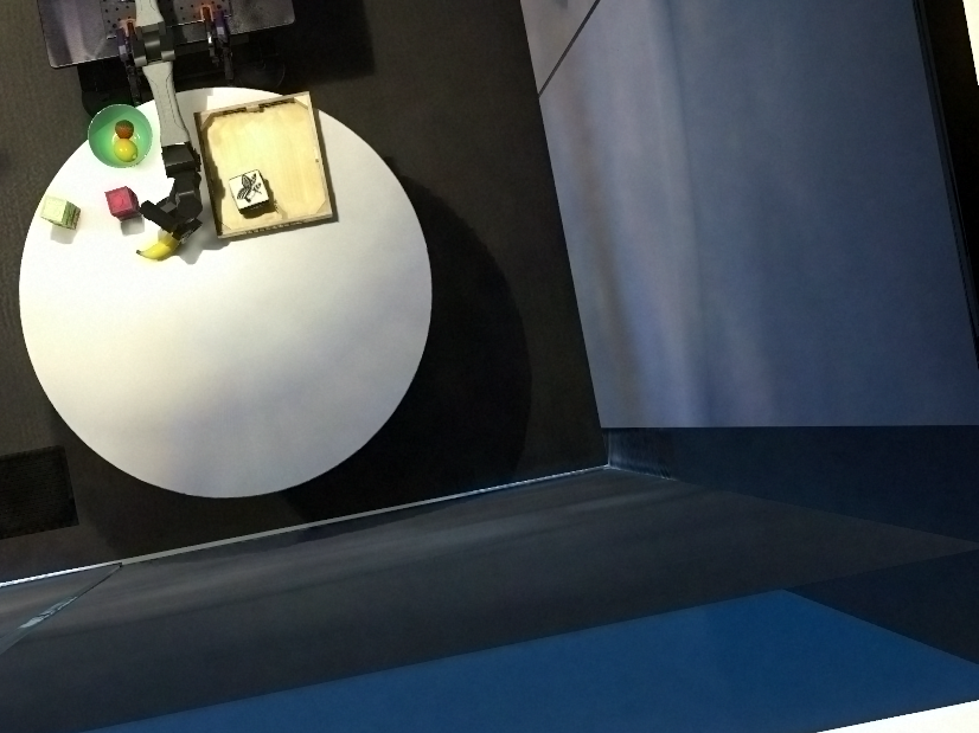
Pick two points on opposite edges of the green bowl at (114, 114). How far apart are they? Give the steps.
Physical size ≈ 14.8 cm
Opposite edges: (97, 113), (143, 159)
Apparent size = √((143 - 97)² + (159 - 113)²) = 65 px
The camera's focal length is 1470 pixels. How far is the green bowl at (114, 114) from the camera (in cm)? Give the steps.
Depth = focal length × physical size / apparent size = 1470 × 14.8 / 65 = 334.7 cm
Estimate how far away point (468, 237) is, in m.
4.318
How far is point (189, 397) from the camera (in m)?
3.574
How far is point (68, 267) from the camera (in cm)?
356.0
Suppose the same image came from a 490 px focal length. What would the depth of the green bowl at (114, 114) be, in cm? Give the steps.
Depth = focal length × physical size / apparent size = 490 × 14.8 / 65 = 111.6 cm
